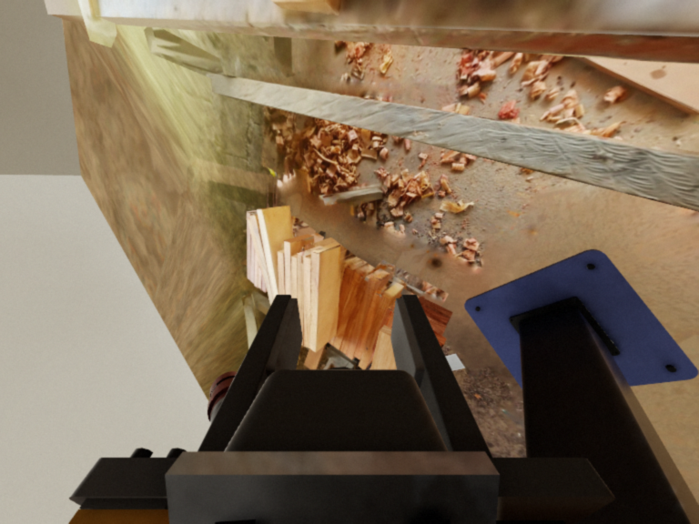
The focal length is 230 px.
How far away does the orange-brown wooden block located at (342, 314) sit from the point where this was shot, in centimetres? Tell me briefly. The orange-brown wooden block located at (342, 314) has a depth from the camera of 56.9 cm.
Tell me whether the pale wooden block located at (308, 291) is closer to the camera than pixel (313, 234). Yes.
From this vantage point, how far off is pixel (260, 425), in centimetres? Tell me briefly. Pixel (260, 425) sits 2.5 cm from the camera.
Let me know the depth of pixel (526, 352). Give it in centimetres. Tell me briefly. From where the picture was taken, pixel (526, 352) is about 63.3 cm away.
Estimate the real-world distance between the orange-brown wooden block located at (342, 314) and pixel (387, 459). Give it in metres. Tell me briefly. The orange-brown wooden block located at (342, 314) and pixel (387, 459) are 0.561 m apart.
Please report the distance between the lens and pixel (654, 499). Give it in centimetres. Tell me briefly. The z-distance from the camera to pixel (654, 499) is 27.8 cm.
